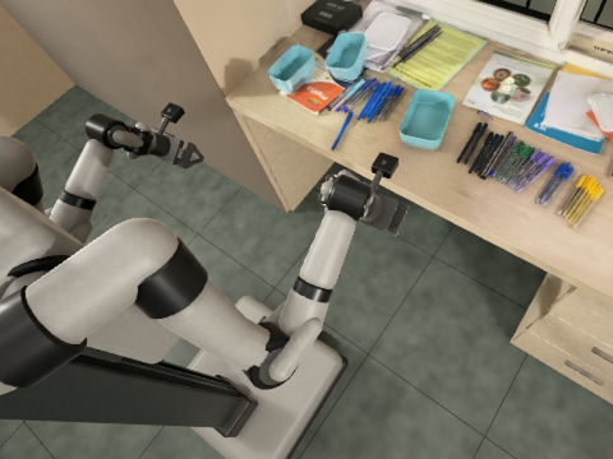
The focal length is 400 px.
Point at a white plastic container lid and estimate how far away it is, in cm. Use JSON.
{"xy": [609, 120], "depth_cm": 105.2}
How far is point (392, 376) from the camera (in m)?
1.529
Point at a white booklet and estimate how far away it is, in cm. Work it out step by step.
Pixel: (501, 89)
Edge pixels: (481, 70), (536, 100)
Size in the image = sqrt((536 - 481)**2 + (100 - 70)**2) = 63 px
Actual size ~ 18.8 cm
Depth = focal length * actual size / size in the image = 400 * 18.8 / 63 = 119.4 cm
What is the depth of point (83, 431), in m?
1.564
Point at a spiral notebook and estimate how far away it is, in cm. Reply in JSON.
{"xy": [365, 19], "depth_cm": 135.8}
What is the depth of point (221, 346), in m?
0.541
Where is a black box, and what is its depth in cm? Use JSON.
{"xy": [333, 13], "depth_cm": 133.7}
